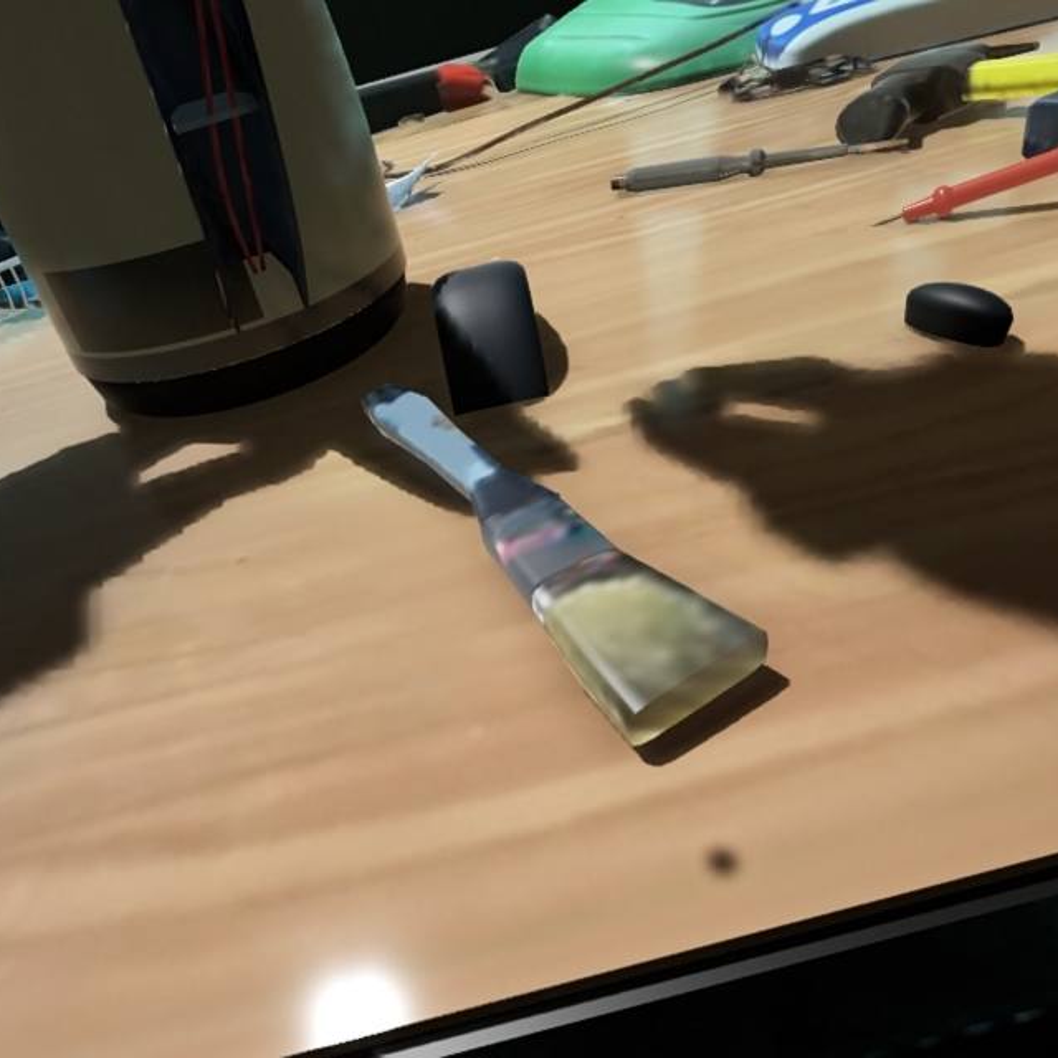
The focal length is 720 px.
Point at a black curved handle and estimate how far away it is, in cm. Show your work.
Pixel: (481, 324)
Edges: (439, 345), (537, 326)
Size in the image = √((537 − 439)² + (345 − 326)²) = 100 px
True size ≈ 3.2 cm
Depth = focal length × true size / size in the image = 720 × 3.2 / 100 = 23.0 cm
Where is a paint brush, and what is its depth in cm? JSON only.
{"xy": [572, 592], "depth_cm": 14.1}
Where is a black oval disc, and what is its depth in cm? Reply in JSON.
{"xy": [931, 306], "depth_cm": 20.2}
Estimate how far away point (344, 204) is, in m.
0.26
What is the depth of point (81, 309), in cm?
25.7
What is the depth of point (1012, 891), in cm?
9.8
